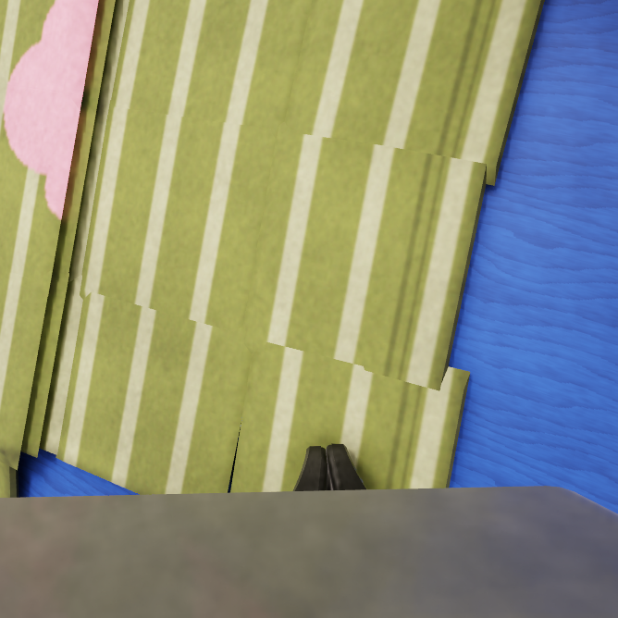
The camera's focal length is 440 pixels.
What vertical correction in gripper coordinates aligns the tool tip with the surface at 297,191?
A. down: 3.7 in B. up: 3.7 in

B. up: 3.7 in

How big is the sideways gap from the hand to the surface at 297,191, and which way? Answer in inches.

left: 0.4 in

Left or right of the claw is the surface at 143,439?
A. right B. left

B. left

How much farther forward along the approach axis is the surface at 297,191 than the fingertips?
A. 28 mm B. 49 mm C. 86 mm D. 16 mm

A. 28 mm

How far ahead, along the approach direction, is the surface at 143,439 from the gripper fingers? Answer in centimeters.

2.4 cm

